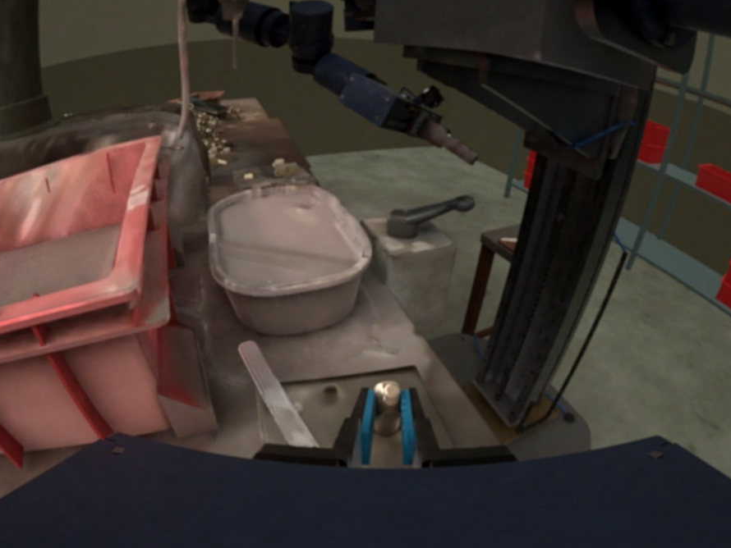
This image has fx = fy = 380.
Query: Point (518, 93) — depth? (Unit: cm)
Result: 30.4 centimeters
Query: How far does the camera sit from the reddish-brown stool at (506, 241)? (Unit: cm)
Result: 96.2 centimeters
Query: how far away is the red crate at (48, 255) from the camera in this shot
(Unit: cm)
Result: 31.8 centimeters
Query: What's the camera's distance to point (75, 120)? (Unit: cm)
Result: 41.9 centimeters
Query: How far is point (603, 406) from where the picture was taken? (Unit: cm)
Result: 122.0 centimeters
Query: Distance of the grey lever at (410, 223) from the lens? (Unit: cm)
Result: 38.6 centimeters
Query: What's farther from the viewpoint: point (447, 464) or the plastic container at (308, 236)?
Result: the plastic container at (308, 236)
